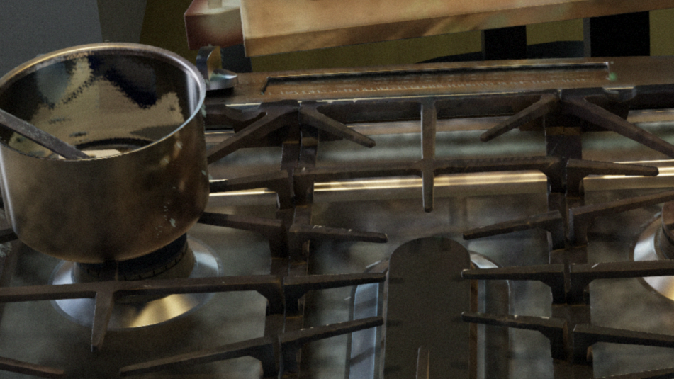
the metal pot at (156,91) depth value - 2.47 m
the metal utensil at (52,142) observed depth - 2.42 m
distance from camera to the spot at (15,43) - 3.92 m
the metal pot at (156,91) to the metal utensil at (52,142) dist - 0.10 m
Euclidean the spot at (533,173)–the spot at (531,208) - 0.04 m
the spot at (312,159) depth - 2.55 m
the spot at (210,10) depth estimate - 2.90 m
